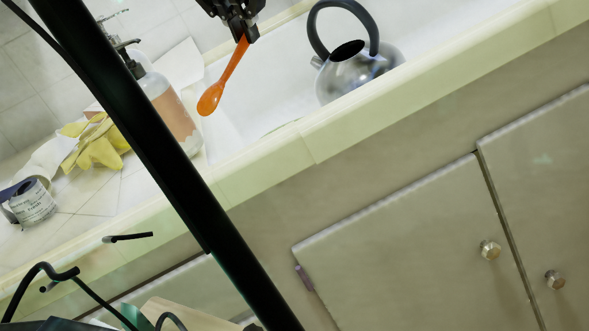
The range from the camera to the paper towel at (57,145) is 1029 millimeters.
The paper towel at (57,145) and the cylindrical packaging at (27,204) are 148 millimeters apart.
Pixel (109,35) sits 949 millimeters from the camera.
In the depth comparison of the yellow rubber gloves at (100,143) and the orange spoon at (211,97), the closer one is the orange spoon.
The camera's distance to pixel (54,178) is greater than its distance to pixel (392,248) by 173 millimeters.
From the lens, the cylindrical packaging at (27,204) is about 913 millimeters away.
